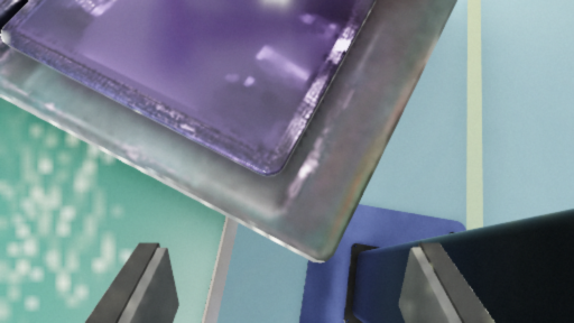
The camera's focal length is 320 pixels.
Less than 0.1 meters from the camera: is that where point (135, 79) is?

no

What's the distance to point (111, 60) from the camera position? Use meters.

0.157

